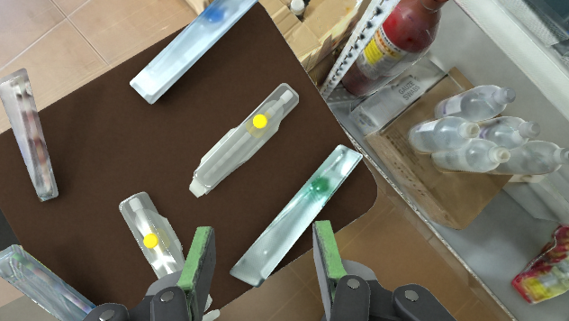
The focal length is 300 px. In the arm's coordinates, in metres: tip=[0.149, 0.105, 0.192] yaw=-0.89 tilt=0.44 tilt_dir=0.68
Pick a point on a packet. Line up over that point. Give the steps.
Packet: pixel (318, 186)
Spot straight below the gripper: (267, 210)
Error right in the picture ≈ 0.043 m
Error up in the picture ≈ 0.020 m
Picture right, in the arm's axes = (cos(yaw), sin(yaw)) = (cos(-0.89), sin(-0.89)) = (0.629, -0.777)
Picture up, in the arm's axes = (-sin(yaw), cos(yaw)) = (0.777, 0.629)
Move = error right × picture right + error up × picture up = 0.043 × (0.629, -0.777) + 0.020 × (0.777, 0.629) = (0.043, -0.021) m
Target = tip + move = (0.149, 0.105) + (0.043, -0.021) = (0.192, 0.084) m
Length of the move = √(0.043² + (-0.021)²) = 0.048 m
Lined up before the move (within 0.02 m)? 0.048 ≥ 0.02, so no
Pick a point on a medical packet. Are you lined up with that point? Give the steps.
Medical packet: pixel (74, 304)
Spot straight below the gripper: (267, 210)
Error right in the picture ≈ -0.154 m
Error up in the picture ≈ -0.062 m
Picture right, in the arm's axes = (cos(yaw), sin(yaw)) = (cos(-0.89), sin(-0.89)) = (0.629, -0.777)
Picture up, in the arm's axes = (-sin(yaw), cos(yaw)) = (0.777, 0.629)
Move = error right × picture right + error up × picture up = -0.154 × (0.629, -0.777) + (-0.062) × (0.777, 0.629) = (-0.145, 0.081) m
Target = tip + move = (0.149, 0.105) + (-0.145, 0.081) = (0.004, 0.186) m
Length of the move = √((-0.145)² + 0.081²) = 0.166 m
Lined up (within 0.02 m)? 0.166 ≥ 0.02, so no
